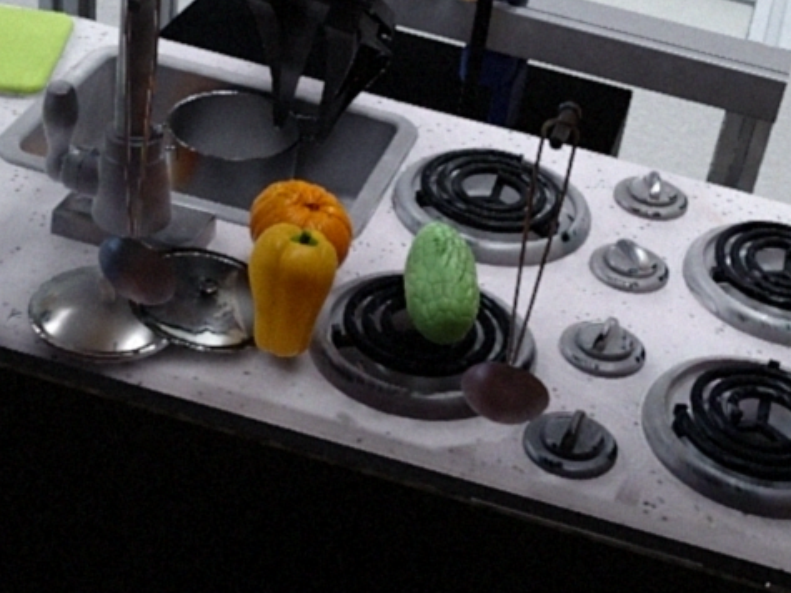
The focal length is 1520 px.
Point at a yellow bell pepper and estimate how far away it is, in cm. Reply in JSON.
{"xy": [307, 264], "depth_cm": 82.1}
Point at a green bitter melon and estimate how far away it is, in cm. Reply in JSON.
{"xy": [443, 290], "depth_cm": 83.8}
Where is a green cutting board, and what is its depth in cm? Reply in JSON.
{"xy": [19, 52], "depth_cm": 107.5}
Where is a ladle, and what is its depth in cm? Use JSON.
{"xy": [515, 388], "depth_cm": 76.3}
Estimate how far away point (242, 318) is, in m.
0.867
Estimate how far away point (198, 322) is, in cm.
85.1
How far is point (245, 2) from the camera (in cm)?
150.3
